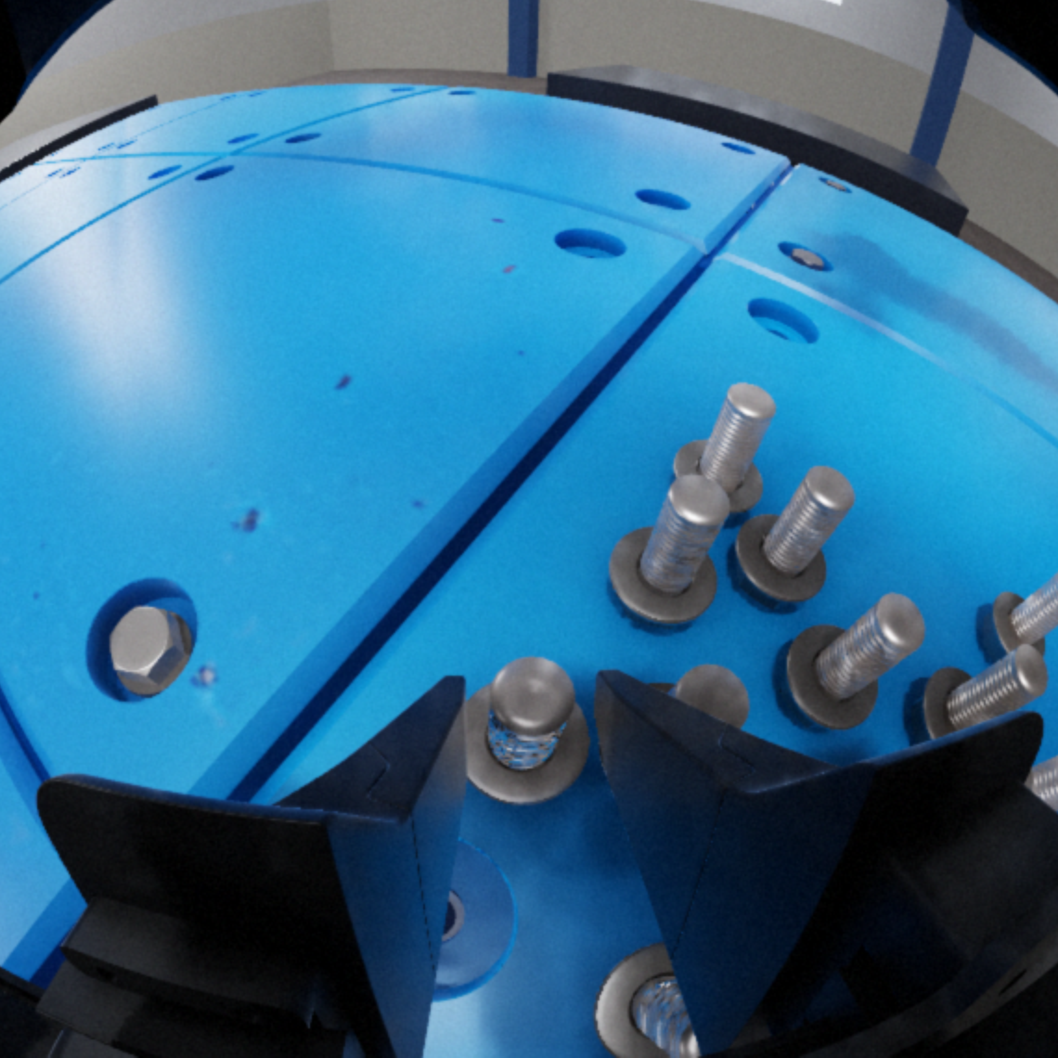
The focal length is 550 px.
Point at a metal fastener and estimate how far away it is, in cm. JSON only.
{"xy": [802, 665], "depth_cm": 13.3}
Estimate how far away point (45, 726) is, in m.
0.13
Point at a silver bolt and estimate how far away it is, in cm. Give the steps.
Pixel: (544, 711)
Endpoints: (490, 711), (569, 717)
Span in the image = sqrt((569 - 490)^2 + (717 - 711)^2) = 79 px
Actual span: about 1.5 cm
Distance = focal length * actual span / span in the image = 550 * 1.5 / 79 = 10.4 cm
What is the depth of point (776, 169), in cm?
47.9
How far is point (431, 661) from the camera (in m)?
0.15
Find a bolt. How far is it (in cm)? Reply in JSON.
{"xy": [138, 650], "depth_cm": 15.1}
